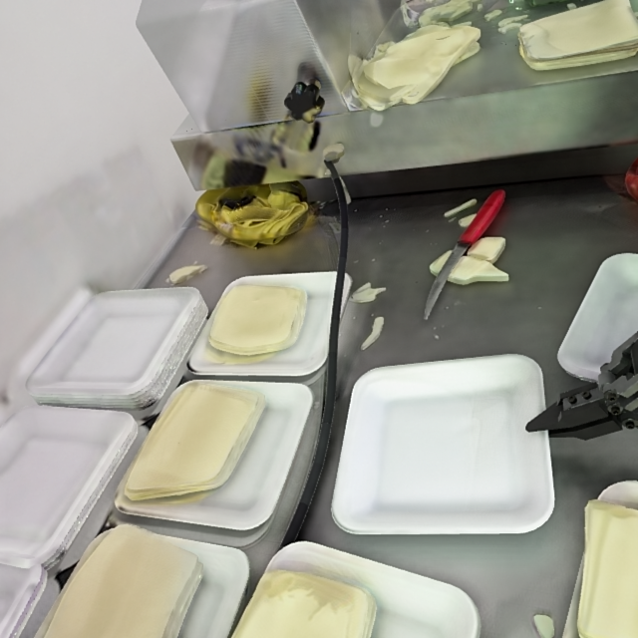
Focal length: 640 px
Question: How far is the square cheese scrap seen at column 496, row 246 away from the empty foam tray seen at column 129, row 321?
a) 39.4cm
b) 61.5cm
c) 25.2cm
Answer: a

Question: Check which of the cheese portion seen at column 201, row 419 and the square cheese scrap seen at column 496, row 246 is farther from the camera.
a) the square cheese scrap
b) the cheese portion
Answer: a

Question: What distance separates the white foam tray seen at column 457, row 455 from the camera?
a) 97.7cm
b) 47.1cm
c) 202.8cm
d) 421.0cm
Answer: b

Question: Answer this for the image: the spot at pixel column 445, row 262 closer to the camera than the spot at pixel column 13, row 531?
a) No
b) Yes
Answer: a

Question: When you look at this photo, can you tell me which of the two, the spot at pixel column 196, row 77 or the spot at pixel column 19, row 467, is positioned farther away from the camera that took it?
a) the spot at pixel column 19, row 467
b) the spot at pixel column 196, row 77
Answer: b

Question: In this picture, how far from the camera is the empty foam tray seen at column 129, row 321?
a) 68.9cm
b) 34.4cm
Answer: a

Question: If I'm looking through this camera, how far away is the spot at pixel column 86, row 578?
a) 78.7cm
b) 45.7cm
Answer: b

